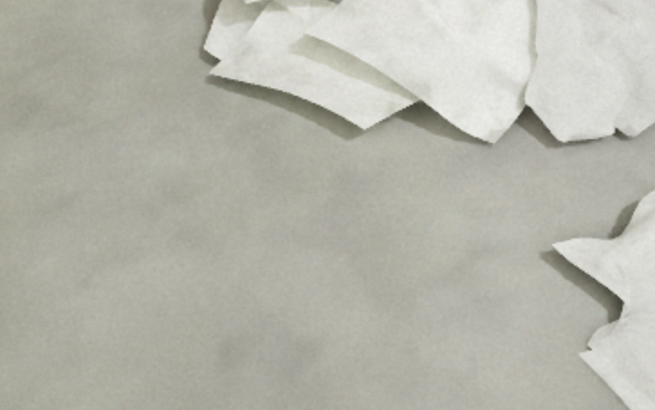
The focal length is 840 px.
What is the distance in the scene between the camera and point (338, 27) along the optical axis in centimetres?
47.7

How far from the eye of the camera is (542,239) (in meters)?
0.431

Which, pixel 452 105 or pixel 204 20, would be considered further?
pixel 204 20

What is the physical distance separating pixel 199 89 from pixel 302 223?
11.6 cm

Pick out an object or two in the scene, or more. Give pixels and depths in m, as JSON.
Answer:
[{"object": "crumpled tissue", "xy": [625, 80], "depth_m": 0.480}, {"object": "crumpled white tissues", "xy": [430, 4], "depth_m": 0.492}]

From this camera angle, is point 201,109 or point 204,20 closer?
point 201,109

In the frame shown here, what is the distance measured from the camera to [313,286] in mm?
413

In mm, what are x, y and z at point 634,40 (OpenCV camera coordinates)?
(172, -93, 492)

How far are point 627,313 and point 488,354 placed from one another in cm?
6.6

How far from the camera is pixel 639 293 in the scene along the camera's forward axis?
1.321ft

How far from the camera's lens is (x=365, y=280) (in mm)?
415

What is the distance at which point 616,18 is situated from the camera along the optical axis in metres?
0.498

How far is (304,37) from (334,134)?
6.8cm

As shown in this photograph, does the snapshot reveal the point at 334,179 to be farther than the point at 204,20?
No

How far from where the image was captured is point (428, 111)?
48.3 cm

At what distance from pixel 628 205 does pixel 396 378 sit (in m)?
0.156

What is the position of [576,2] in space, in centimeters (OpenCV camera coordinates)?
(14.3, -11.7, 50.0)

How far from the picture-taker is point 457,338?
398 millimetres
